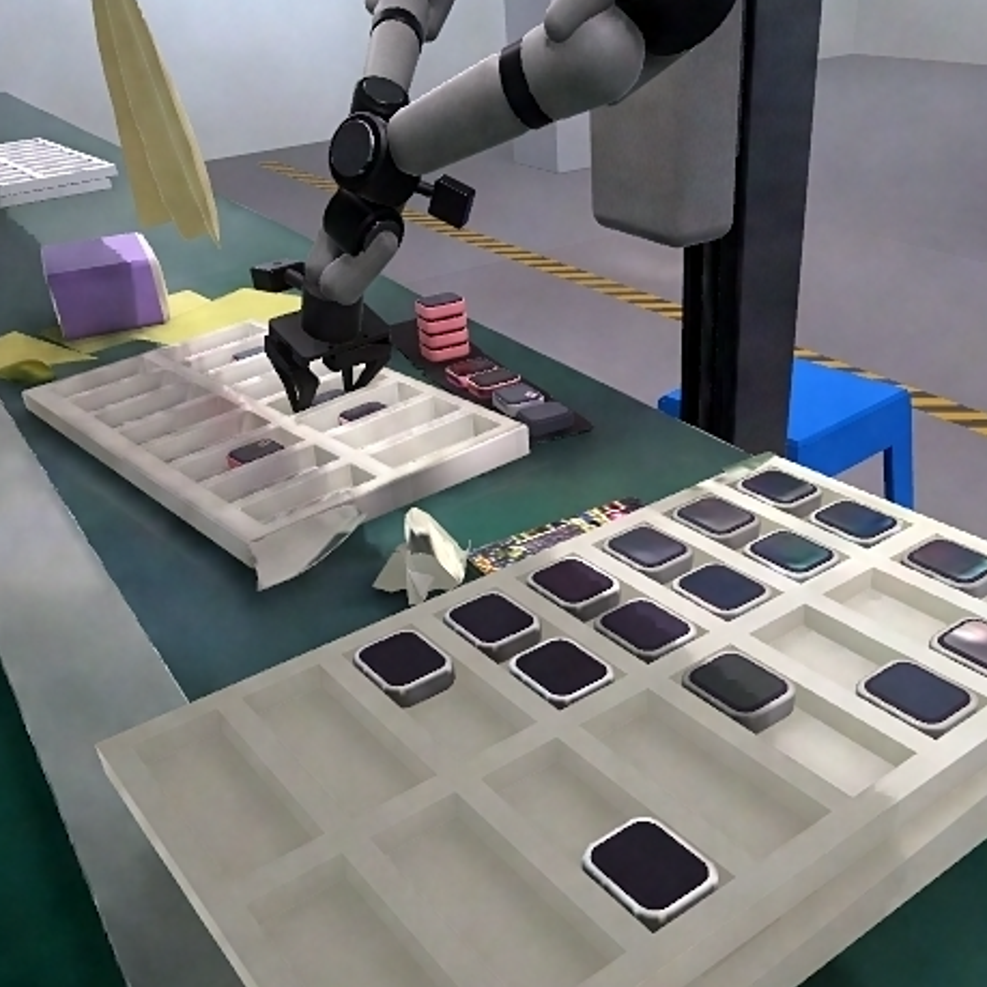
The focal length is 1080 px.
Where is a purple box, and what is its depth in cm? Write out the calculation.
Position in the image: (91, 293)
Opposite edges: (51, 294), (163, 274)
Size in the image = √((163 − 51)² + (294 − 274)²) = 114 px
True size ≈ 13.6 cm
Distance from the camera = focal length × true size / size in the image = 1080 × 13.6 / 114 = 128.8 cm
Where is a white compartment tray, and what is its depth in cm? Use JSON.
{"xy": [175, 422], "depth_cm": 109.4}
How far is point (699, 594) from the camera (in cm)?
60.3
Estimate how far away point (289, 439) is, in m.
1.031
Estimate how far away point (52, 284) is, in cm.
132.8
